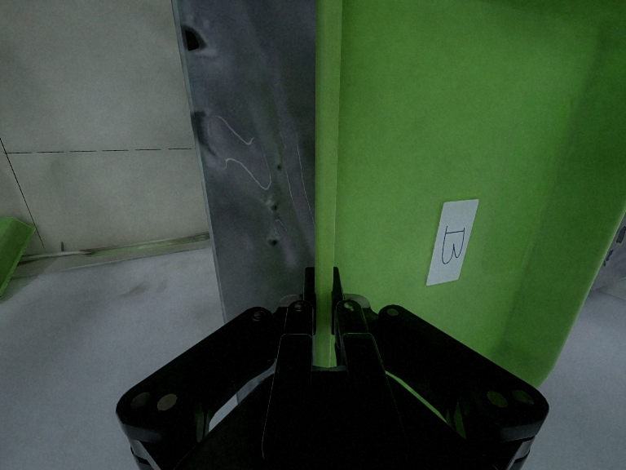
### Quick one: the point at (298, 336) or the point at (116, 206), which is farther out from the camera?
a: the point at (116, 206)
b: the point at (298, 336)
a: the point at (116, 206)

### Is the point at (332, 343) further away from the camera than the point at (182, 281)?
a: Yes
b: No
b: No

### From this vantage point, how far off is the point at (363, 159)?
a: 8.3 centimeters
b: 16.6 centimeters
b: 16.6 centimeters

